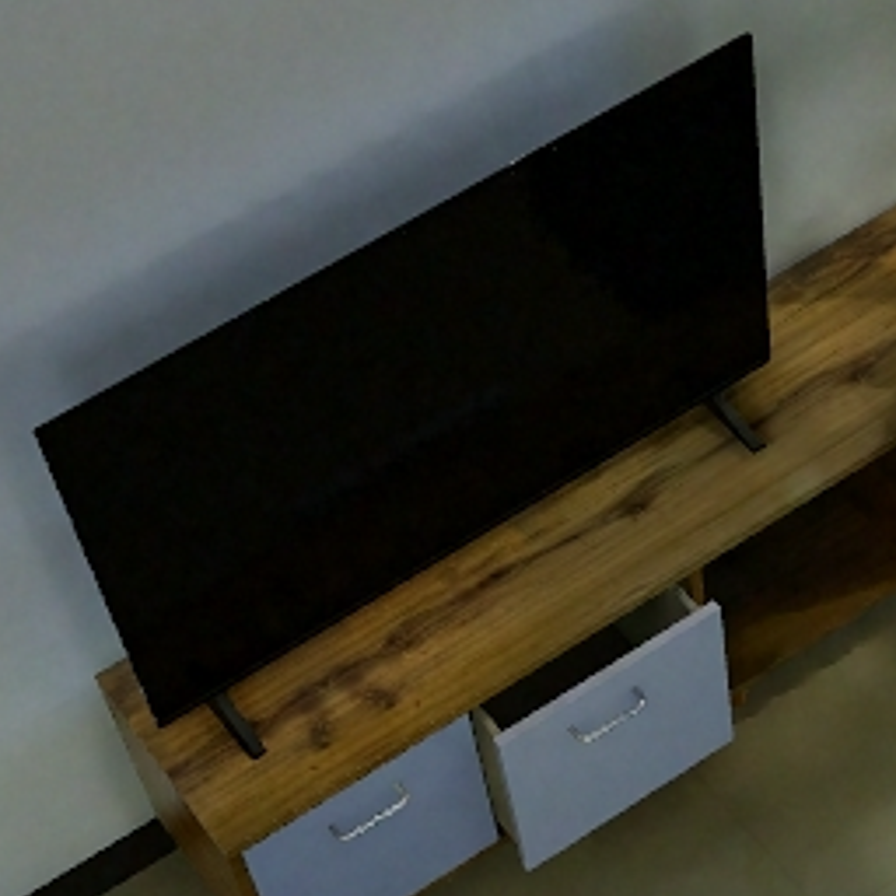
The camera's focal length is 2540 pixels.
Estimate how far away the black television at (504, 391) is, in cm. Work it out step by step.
Real span ≈ 96.1 cm
Edges: (108, 613), (762, 248)
Span in pixels = sqrt((762 - 108)^2 + (613 - 248)^2) = 749 px
Distance = focal length * real span / span in pixels = 2540 * 96.1 / 749 = 325.9 cm
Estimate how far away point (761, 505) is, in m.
3.35
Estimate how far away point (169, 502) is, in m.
2.92
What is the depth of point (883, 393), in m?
3.45
